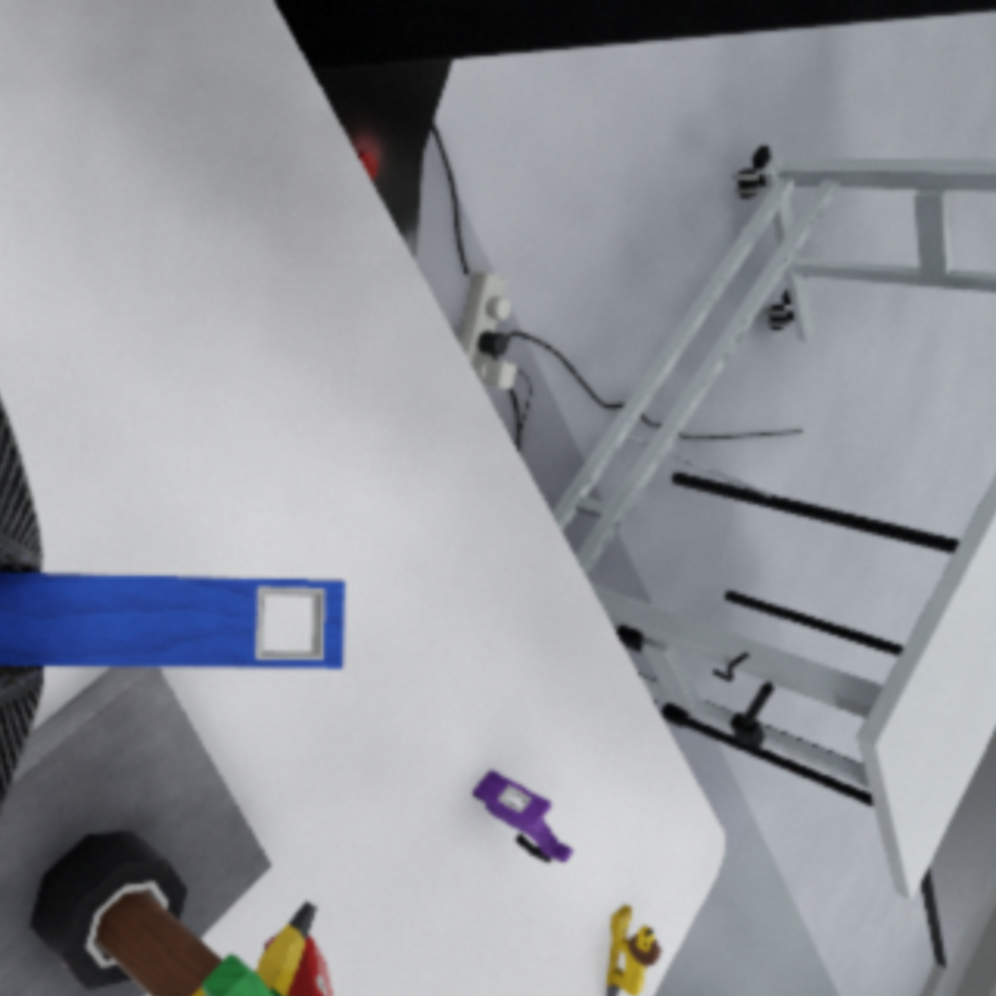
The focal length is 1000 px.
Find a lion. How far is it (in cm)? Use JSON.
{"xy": [645, 947], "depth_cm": 71.6}
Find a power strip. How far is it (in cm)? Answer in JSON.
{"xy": [487, 291], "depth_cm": 156.9}
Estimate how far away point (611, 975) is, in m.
0.747
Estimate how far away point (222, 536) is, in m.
0.378
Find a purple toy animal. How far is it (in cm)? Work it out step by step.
Location: (490, 789)
Opposite edges: (485, 773), (569, 857)
Size in the image = √((569 - 485)² + (857 - 773)²) = 119 px
Real size ≈ 6.2 cm
Distance from the camera = focal length · real size / size in the image = 1000 · 6.2 / 119 = 52.1 cm
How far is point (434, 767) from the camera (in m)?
0.518
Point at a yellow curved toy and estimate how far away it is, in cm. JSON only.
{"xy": [284, 957], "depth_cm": 27.9}
